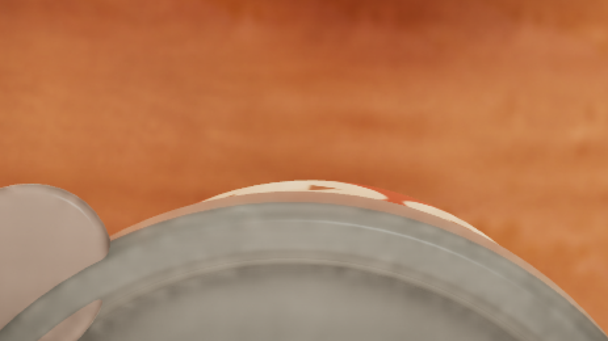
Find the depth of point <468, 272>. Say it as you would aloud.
Nine centimetres

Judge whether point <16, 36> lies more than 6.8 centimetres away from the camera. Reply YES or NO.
YES

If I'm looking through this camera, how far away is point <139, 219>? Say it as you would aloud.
Seventeen centimetres

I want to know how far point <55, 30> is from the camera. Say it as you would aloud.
Sixteen centimetres

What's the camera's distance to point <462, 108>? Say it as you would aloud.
Sixteen centimetres

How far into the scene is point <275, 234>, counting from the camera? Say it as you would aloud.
Nine centimetres

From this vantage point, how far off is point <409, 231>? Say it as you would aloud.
Nine centimetres

